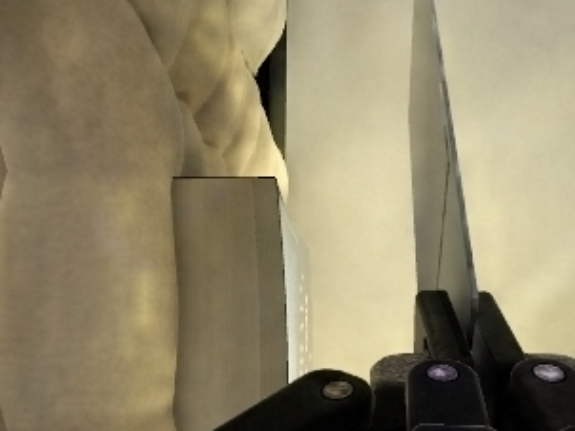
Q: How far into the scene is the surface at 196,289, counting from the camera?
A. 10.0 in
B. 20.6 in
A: A.
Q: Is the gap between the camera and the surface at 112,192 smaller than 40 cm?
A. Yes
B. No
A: A.
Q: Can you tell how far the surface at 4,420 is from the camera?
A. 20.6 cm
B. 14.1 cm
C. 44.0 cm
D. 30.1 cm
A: A.
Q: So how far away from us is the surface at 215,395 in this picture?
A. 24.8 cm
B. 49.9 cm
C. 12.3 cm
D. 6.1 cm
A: A.
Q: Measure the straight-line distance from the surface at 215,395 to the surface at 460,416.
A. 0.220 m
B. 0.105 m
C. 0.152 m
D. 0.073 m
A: C.
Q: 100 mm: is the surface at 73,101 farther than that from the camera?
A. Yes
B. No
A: A.
